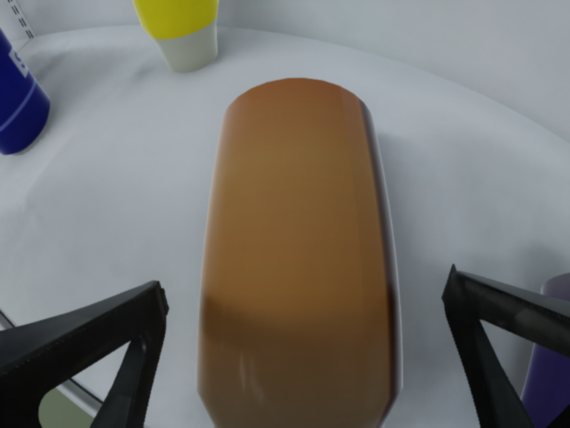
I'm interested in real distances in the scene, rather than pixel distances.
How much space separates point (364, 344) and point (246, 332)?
0.027 m

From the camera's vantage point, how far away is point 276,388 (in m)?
0.054

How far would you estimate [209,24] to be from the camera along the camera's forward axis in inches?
6.23

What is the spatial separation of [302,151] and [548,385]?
145 millimetres

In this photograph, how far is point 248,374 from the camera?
0.057 m

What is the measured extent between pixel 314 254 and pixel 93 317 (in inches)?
2.00

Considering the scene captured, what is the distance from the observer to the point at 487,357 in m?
0.064

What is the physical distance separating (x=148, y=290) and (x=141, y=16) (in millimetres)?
166

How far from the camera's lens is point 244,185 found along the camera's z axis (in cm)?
7.8

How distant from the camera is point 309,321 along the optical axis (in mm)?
60

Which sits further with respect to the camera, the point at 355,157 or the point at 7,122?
the point at 7,122

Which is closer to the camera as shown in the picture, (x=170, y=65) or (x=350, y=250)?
(x=350, y=250)

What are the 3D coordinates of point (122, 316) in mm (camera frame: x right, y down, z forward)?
(-38, 24, 57)

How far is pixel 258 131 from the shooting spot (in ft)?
0.274

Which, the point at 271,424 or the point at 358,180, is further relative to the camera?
the point at 358,180

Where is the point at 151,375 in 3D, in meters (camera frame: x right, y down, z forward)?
(-0.038, 0.046, 0.068)

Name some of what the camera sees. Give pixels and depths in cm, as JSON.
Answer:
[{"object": "brown container", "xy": [298, 326], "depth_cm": 6.0}]

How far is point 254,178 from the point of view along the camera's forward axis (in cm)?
7.7
